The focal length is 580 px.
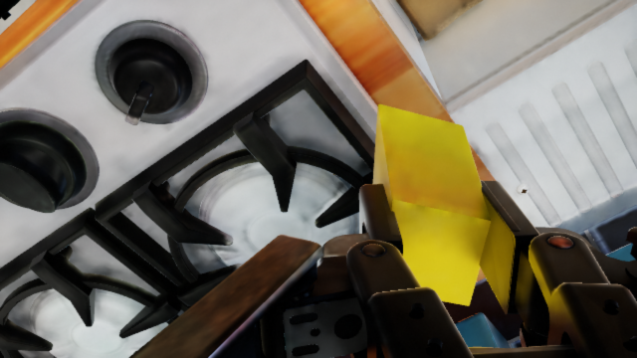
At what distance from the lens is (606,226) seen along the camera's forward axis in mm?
336

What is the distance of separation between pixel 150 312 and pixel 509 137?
21.6 cm

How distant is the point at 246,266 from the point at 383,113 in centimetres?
7.6

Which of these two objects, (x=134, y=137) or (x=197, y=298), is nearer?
(x=134, y=137)

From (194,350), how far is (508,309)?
0.082 meters

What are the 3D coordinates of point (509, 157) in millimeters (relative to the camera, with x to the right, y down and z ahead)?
(102, -11, 314)

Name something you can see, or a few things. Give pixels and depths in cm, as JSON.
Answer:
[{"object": "stove knob", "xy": [53, 166], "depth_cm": 27.4}]

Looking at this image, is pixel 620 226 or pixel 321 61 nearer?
pixel 321 61

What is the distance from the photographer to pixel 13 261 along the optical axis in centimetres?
32.6

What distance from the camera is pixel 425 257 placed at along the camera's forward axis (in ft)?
0.527

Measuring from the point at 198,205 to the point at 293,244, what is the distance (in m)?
0.197

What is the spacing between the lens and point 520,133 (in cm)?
30.3

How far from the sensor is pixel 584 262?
0.117m

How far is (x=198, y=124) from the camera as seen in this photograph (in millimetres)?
278

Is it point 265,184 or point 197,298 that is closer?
point 265,184

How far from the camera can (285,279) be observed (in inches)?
4.23

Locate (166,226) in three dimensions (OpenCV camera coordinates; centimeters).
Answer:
(-7.5, 2.3, 28.7)

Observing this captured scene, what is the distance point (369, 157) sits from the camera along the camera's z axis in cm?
27.6
